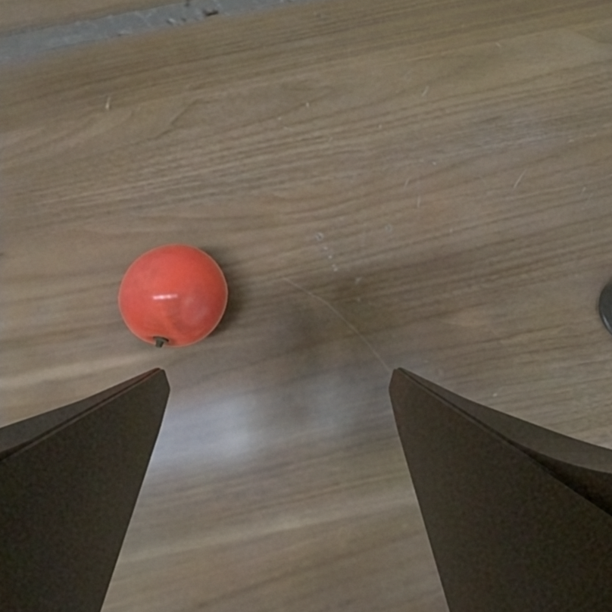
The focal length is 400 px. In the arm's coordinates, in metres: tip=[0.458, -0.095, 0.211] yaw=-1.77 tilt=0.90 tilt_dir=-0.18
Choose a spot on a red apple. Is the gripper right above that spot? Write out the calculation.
Red apple: pixel (172, 276)
Going straight down, the gripper lands at: (287, 367)
Gap right in the image ≈ -0.056 m
Gap up in the image ≈ 0.045 m
Image right, in the arm's axes = (cos(yaw), sin(yaw)) = (cos(-1.77), sin(-1.77)) = (-0.198, -0.980)
Image up, in the arm's axes = (-sin(yaw), cos(yaw)) = (0.980, -0.198)
Move = gap right × image right + gap up × image up = -0.056 × (-0.198, -0.980) + 0.045 × (0.980, -0.198) = (0.055, 0.046) m
Goal = tip + move = (0.458, -0.095) + (0.055, 0.046) = (0.513, -0.049) m
Distance to move = √(0.055² + 0.046²) = 0.072 m
Lined up (within 0.02 m)? 0.072 ≥ 0.02, so no
